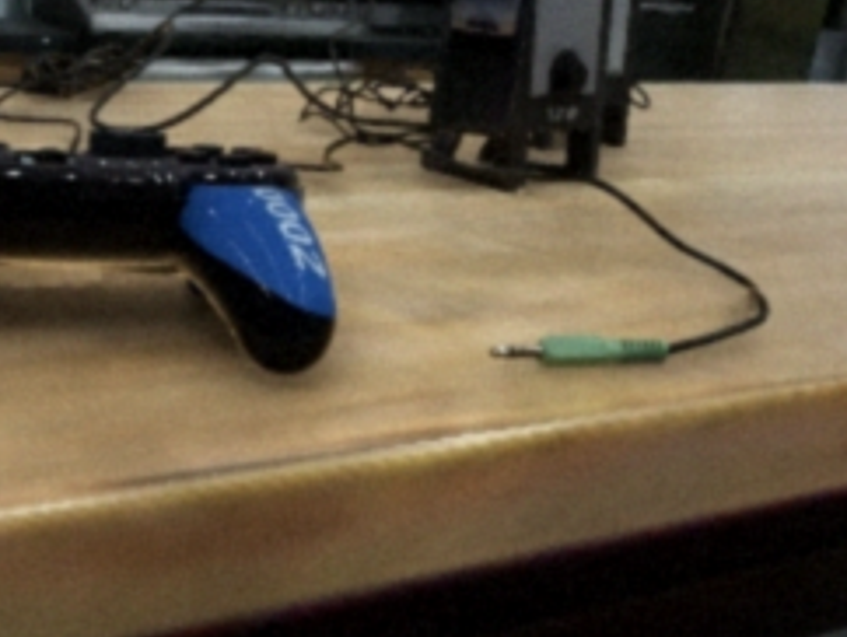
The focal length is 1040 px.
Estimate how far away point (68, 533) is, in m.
0.21
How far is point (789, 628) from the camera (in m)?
0.37
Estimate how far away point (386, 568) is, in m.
0.25
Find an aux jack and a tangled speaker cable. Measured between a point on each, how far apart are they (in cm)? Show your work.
Aux jack: pixel (589, 355), depth ~ 28.1 cm
Tangled speaker cable: pixel (64, 82), depth ~ 63.5 cm
Difference across the image ~ 29.5 cm
Depth difference = 63.5 - 28.1 = 35.4 cm
Distance = sqrt(difference across the image**2 + depth difference**2) = sqrt(29.5**2 + 35.4**2) = 46.1 cm
